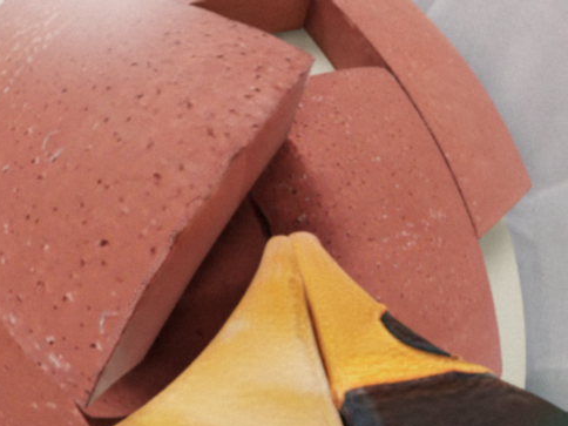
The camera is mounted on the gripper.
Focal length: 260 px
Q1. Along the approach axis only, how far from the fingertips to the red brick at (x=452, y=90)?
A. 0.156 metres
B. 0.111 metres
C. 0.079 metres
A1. B

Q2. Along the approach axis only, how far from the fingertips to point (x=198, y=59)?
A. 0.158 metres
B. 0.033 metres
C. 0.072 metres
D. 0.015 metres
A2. D

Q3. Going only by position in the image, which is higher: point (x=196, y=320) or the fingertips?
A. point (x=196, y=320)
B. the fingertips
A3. B

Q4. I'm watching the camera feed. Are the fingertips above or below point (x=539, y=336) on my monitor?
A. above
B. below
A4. A

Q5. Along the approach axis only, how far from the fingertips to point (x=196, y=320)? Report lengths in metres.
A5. 0.006 metres

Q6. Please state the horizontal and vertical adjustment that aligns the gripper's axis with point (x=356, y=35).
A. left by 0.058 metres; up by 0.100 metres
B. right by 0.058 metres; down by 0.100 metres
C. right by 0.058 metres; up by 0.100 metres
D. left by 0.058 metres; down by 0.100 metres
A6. C

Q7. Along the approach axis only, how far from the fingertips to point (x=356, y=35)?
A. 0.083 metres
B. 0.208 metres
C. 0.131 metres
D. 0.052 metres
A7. C

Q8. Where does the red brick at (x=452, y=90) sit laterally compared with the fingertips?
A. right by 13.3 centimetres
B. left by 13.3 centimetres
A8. A

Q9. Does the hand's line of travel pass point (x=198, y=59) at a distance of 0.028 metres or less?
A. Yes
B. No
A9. B

